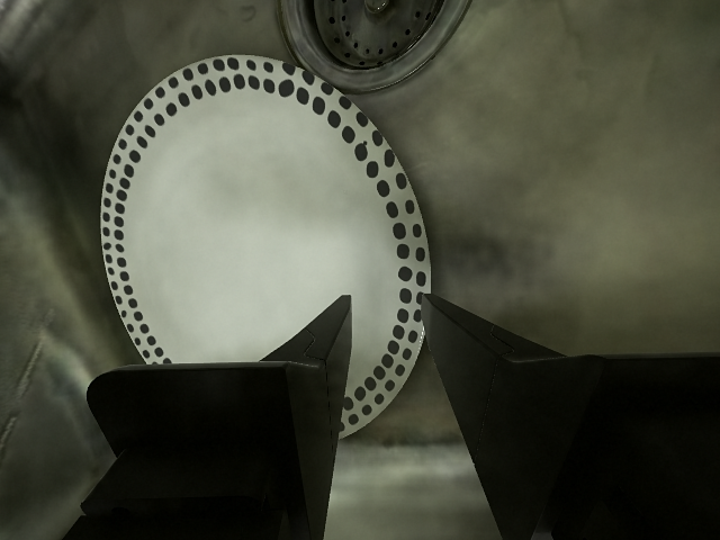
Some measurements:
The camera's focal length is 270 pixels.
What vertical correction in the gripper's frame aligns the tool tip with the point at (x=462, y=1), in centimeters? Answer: up: 13.0
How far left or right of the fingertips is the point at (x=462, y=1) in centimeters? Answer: right: 4.1
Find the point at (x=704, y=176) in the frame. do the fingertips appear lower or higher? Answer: lower
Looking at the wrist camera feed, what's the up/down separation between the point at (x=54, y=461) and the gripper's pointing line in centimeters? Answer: down: 17.8
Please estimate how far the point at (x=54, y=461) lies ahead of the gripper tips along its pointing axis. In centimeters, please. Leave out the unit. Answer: 5.3
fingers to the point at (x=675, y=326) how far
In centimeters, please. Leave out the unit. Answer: 14.0
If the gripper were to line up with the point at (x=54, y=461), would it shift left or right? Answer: left
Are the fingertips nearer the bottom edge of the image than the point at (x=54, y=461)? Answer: no
